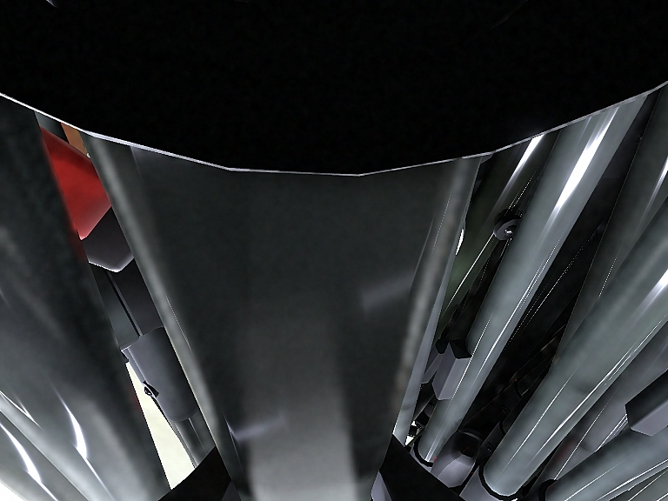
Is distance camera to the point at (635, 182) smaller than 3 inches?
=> no
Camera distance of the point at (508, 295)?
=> The depth is 18.2 centimetres.
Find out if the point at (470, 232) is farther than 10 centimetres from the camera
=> yes
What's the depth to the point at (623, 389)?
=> Maybe 20.9 centimetres.
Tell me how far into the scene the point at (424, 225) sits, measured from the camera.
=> The depth is 3.2 centimetres.
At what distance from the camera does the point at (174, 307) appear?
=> Somewhere near 3.6 centimetres.
